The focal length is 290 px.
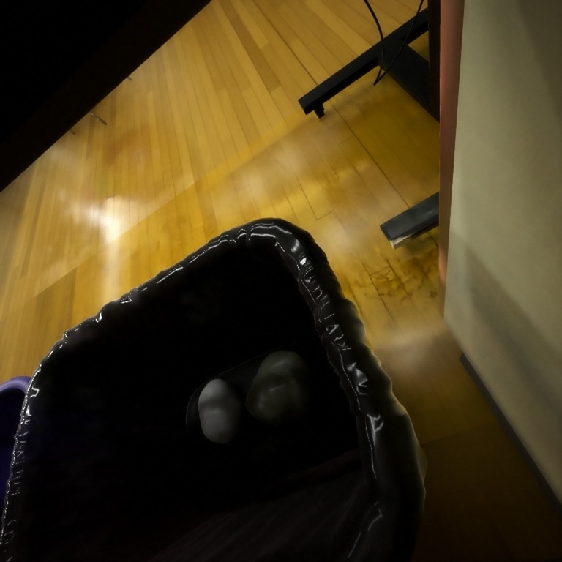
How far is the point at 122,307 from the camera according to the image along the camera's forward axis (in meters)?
0.32

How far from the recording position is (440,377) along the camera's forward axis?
1.953 ft

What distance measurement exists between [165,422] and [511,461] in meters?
0.60

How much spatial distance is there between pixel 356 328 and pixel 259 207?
0.88 meters

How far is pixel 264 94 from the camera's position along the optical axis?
1266 mm

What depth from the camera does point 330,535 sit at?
189 millimetres

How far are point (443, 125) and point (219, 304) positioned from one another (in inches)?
11.11

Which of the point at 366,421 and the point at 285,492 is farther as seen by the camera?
the point at 285,492

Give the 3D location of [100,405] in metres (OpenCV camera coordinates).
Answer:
(-0.248, 0.171, 0.396)

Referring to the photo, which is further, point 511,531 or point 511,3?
point 511,531

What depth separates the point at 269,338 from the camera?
46.5cm

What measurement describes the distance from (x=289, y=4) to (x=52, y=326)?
1.98 meters

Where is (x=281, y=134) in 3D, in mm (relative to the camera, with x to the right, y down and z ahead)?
(1, -568, 1113)

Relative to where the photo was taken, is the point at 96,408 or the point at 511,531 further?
the point at 511,531

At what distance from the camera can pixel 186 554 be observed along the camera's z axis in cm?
28.4

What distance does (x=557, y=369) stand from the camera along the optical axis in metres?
0.20

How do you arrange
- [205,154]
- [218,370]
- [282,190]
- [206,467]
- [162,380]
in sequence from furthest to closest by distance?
1. [205,154]
2. [282,190]
3. [218,370]
4. [162,380]
5. [206,467]

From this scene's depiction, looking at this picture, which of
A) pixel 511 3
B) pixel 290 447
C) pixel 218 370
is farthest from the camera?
pixel 218 370

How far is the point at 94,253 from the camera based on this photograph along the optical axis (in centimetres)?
142.8

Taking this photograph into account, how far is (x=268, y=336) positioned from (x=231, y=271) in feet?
0.59

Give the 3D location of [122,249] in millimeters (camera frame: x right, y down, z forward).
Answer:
(-730, -143, 1325)

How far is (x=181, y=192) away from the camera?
1276 millimetres

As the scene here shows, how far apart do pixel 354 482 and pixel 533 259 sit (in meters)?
0.28
